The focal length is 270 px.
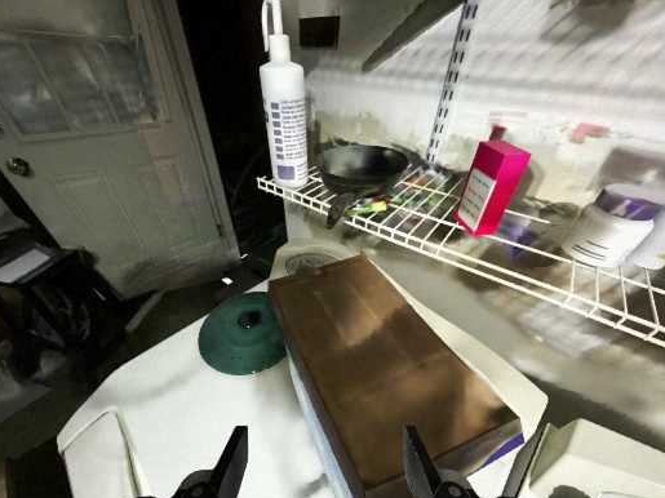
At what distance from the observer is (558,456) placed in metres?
0.397

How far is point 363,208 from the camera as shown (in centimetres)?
50.5

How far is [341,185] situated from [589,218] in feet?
1.235

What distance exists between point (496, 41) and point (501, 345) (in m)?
0.743

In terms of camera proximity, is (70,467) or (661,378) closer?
(70,467)

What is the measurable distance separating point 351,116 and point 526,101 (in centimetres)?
40.3

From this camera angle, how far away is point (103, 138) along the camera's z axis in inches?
53.89

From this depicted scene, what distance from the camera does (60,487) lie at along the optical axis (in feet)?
3.482

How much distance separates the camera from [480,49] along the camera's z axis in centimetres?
54.8

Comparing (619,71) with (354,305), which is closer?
(354,305)

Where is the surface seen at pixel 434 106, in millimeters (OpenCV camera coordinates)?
(228, -314, 639)

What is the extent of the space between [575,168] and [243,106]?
1771 mm

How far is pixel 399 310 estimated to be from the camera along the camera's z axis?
334mm

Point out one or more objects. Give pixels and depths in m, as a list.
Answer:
- cardboard box [380,368]: 0.268 m
- black frying pan [371,163]: 0.657 m
- white pump bottle [287,146]: 0.542 m
- white tub [610,231]: 0.375 m

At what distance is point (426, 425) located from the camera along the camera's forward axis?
0.731 feet

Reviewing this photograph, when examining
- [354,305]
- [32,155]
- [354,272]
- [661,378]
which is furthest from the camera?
[32,155]

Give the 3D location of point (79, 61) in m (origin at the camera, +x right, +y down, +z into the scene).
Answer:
(-1.099, -0.803, 1.199)

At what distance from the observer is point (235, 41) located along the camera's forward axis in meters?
1.599
